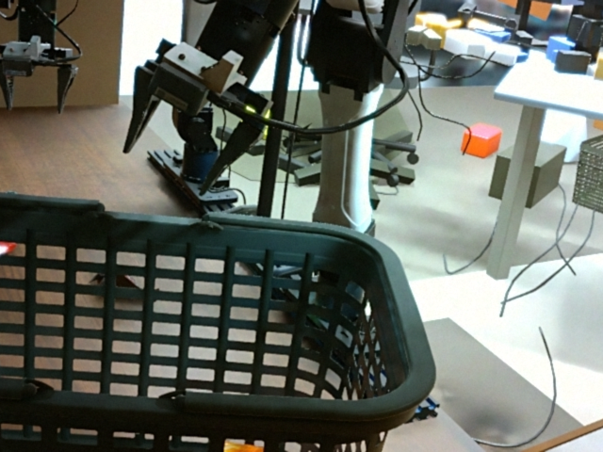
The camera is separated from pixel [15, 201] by 0.80m.
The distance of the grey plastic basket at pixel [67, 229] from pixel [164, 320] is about 0.12m.
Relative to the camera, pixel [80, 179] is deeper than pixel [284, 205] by 0.25m.
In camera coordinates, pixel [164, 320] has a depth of 0.84m.
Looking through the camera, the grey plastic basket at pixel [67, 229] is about 0.81m away.
